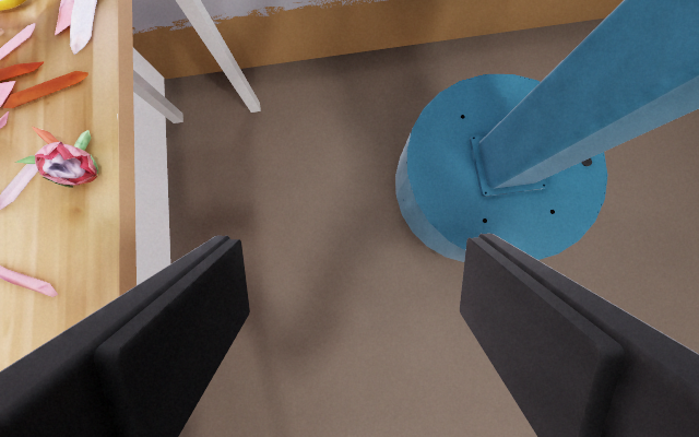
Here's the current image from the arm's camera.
Lateral offset direction of the surface at (79, 154) relative to the TCP: left or right?

left

State the distance between the gripper fingertips and the surface at (56, 173). I need it in cm.

38.2 centimeters

I want to know how far the surface at (79, 154) is from the camera. I need it in cm.

30.3 centimeters

How big a vertical shift, in the gripper's frame, aims the gripper at the surface at (79, 154)? I need it in cm.

up 2.0 centimeters

